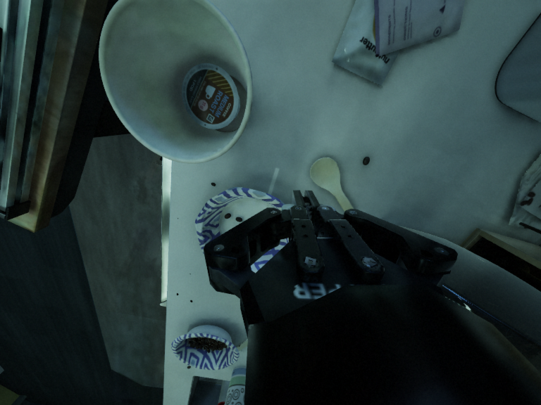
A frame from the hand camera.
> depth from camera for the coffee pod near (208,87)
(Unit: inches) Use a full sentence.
Measured from the camera, the coffee pod near (208,87) is 5.9 inches away.
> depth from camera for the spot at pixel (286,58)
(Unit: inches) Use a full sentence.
Measured from the camera, the spot at pixel (286,58) is 7.3 inches away.
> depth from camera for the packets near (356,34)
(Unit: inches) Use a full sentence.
Measured from the camera, the packets near (356,34) is 6.7 inches away.
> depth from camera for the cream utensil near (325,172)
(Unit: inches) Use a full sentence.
Measured from the camera, the cream utensil near (325,172) is 9.3 inches away.
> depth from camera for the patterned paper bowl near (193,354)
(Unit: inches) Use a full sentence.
Measured from the camera, the patterned paper bowl near (193,354) is 16.5 inches away.
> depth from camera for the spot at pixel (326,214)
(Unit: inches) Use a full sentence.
Measured from the camera, the spot at pixel (326,214) is 4.6 inches away.
